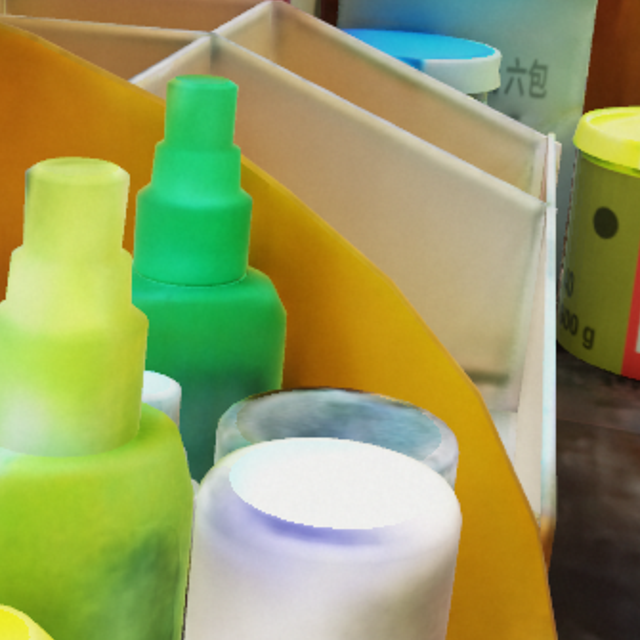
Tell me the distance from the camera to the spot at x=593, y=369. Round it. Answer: Approximately 0.80 m
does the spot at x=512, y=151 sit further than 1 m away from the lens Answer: No
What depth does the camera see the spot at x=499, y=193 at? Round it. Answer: Approximately 0.62 m
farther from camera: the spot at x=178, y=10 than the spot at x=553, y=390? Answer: Yes
